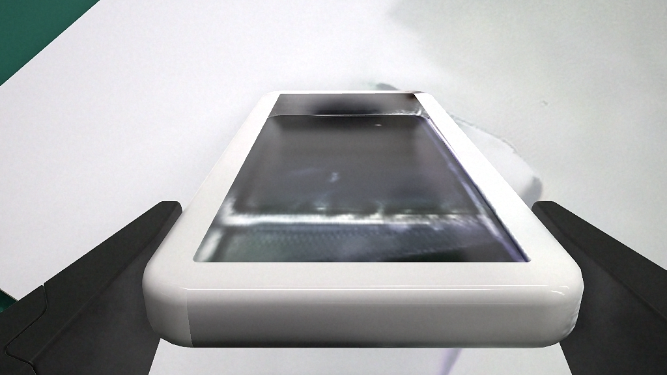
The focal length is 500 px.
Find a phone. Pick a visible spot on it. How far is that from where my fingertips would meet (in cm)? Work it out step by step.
Where the fingertips would meet: at (350, 219), depth ≈ 11.5 cm
Phone: at (309, 267), depth ≈ 8.6 cm
Forward = object depth - fingertip depth = 8.6 - 11.5 = -2.9 cm
Right of the fingertips ≈ -0.8 cm
Down from the fingertips ≈ 0.6 cm
Total distance = sqrt(forward^2 + right^2 + down^2) = sqrt((-2.9)^2 + (-0.8)^2 + 0.6^2) = 3.1 cm
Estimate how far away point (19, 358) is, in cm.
6.5
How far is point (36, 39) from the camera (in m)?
0.284
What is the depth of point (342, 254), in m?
0.114
